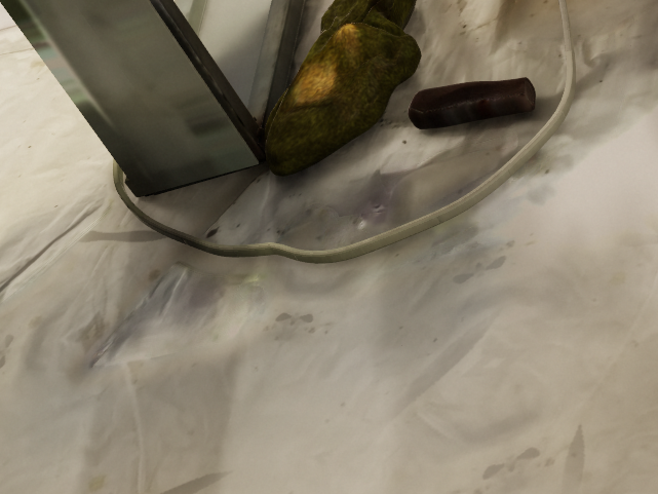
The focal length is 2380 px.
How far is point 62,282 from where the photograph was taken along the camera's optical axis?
1.937m

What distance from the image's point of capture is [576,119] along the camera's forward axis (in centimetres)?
176.4

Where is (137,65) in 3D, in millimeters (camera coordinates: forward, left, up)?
(1849, 149, 141)

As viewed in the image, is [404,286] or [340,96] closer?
[404,286]

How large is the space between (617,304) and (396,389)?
0.167 meters

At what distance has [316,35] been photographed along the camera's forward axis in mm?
2002

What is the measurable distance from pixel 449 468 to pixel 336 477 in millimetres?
89

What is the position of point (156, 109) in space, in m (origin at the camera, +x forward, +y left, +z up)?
(1.880, 0.136, 0.108)

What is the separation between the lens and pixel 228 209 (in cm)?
189.7

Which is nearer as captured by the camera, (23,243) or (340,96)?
(340,96)

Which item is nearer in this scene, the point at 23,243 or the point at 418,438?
the point at 418,438

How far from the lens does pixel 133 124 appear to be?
1896 millimetres

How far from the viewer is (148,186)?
194.4 centimetres

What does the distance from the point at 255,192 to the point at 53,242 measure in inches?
7.67

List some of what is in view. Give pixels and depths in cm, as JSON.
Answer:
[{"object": "dark brown block", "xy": [505, 101], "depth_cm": 178.7}, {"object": "long thin strip", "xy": [322, 255], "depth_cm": 178.2}]

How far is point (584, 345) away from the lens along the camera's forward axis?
1599mm

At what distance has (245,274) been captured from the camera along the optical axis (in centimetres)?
182.9

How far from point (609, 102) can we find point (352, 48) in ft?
0.749
